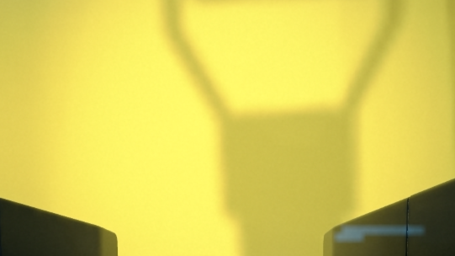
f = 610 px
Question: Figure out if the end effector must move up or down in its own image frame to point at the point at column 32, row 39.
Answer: up

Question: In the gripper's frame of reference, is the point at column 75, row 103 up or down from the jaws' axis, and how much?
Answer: up 1.0 inches

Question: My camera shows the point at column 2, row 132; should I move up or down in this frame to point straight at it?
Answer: up

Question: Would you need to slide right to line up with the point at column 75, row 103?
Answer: nope

